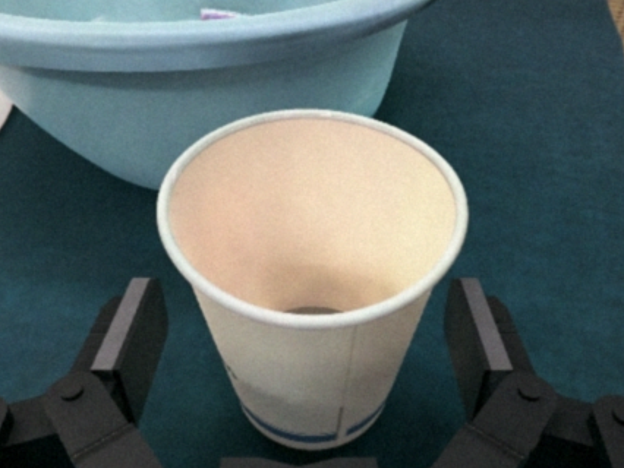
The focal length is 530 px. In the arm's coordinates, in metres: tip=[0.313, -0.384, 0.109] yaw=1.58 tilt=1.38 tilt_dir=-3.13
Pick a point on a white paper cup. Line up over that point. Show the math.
White paper cup: pixel (344, 261)
Where the gripper would land: (307, 350)
Error right in the picture ~ 0.013 m
Error up in the picture ~ 0.020 m
Picture right, in the arm's axes = (cos(yaw), sin(yaw)) = (cos(1.58), sin(1.58)) = (-0.009, 1.000)
Picture up, in the arm's axes = (-sin(yaw), cos(yaw)) = (-1.000, -0.009)
Move = error right * picture right + error up * picture up = 0.013 * (-0.009, 1.000) + 0.020 * (-1.000, -0.009) = (-0.020, 0.013) m
Target = tip + move = (0.313, -0.384) + (-0.020, 0.013) = (0.293, -0.371) m
Distance to move = sqrt((-0.020)**2 + 0.013**2) = 0.024 m
Lined up already (within 0.02 m)? 0.024 >= 0.02, so no
